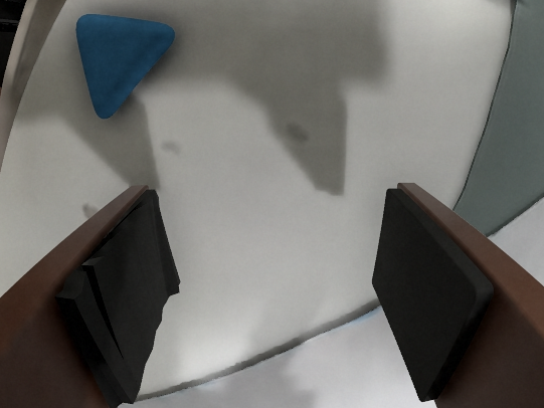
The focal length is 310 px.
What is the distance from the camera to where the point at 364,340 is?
112mm

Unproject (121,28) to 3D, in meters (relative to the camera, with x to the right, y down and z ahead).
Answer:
(-0.041, -0.048, 0.068)

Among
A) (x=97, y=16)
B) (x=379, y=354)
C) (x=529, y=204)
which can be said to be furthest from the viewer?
(x=379, y=354)

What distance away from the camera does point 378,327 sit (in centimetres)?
10.9

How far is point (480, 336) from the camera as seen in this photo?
1.26 inches

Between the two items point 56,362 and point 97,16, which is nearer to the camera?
point 56,362

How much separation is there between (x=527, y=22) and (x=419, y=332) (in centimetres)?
10.5

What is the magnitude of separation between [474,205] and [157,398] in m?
0.170

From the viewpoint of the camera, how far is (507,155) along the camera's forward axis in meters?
0.084

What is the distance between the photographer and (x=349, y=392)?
0.126 meters

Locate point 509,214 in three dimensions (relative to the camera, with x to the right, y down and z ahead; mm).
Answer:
(88, 4, 92)

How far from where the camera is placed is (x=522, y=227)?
0.304 ft

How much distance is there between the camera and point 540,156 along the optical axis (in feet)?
0.273

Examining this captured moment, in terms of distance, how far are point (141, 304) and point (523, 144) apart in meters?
0.122

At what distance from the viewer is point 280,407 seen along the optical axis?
0.431 feet

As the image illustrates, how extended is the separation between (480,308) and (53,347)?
5.3 cm

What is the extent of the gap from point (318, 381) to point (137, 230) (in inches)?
4.40

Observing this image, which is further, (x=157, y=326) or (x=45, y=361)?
(x=157, y=326)

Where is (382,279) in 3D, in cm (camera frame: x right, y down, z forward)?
(2.4, 1.7, 6.4)

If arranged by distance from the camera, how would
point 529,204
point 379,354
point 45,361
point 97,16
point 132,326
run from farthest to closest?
point 379,354
point 529,204
point 97,16
point 132,326
point 45,361

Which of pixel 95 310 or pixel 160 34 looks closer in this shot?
pixel 95 310

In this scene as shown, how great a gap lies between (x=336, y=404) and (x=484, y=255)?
133mm

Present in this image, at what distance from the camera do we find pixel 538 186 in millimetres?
88
